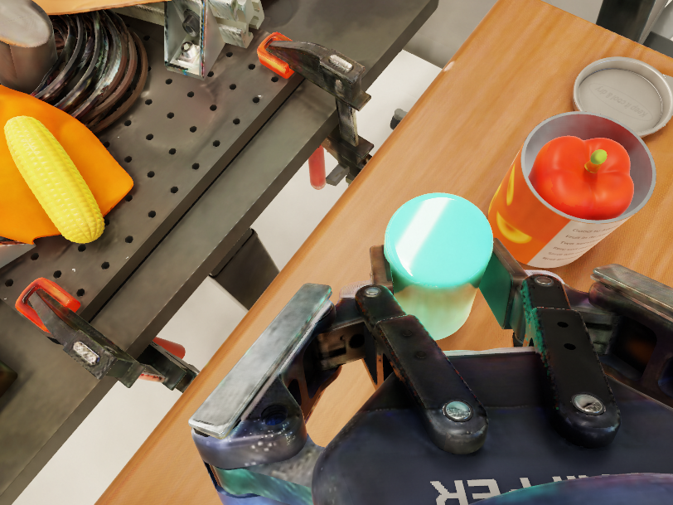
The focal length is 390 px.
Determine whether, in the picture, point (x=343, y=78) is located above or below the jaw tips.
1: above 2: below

1: above

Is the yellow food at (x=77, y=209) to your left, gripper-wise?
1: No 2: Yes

2: Yes

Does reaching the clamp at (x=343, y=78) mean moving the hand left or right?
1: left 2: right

1: left

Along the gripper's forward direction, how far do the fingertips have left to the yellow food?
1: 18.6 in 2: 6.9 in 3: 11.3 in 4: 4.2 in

4: 4.2 in

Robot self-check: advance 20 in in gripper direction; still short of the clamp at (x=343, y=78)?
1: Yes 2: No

2: No

